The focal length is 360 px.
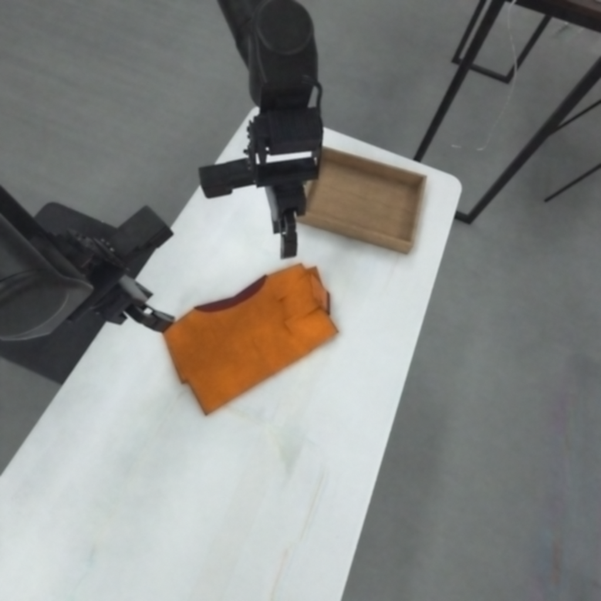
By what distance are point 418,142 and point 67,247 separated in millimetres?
2040

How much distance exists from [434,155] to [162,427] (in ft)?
6.400

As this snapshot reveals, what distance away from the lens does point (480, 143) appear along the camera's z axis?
205.3 centimetres

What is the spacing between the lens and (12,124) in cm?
184.2

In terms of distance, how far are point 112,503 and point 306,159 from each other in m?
0.646

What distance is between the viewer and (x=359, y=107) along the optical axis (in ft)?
6.852

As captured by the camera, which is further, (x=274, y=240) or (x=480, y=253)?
(x=480, y=253)

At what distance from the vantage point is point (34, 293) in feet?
0.973

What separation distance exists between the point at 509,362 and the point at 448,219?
3.199 ft

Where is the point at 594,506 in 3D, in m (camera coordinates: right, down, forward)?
(1.110, 0.779, 1.364)

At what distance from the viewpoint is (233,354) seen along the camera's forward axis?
70.3 centimetres

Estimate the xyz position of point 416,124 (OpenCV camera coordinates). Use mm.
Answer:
(664, -1007, 2070)

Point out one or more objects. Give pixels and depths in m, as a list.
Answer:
- shirt (222, 331): 0.722 m

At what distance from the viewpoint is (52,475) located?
615 mm

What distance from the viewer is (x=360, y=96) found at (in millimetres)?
2123

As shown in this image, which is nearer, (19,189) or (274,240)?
(274,240)

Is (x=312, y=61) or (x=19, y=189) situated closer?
(x=312, y=61)

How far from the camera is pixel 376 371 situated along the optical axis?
730mm
